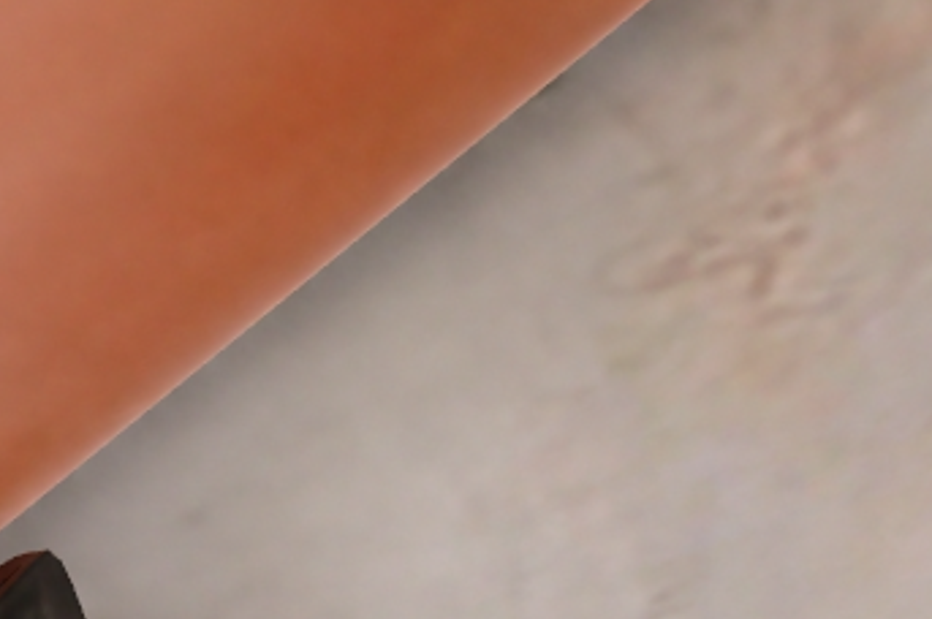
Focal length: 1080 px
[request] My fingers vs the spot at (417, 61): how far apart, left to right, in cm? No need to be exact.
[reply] Approximately 2 cm left.
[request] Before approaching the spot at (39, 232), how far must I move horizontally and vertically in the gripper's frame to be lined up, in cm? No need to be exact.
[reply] Shift 6 cm left and 2 cm up.
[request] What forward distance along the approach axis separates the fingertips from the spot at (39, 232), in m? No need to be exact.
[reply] Approx. 0.03 m.
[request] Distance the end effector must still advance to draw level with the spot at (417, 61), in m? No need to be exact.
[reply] The spot at (417, 61): 0.03 m.
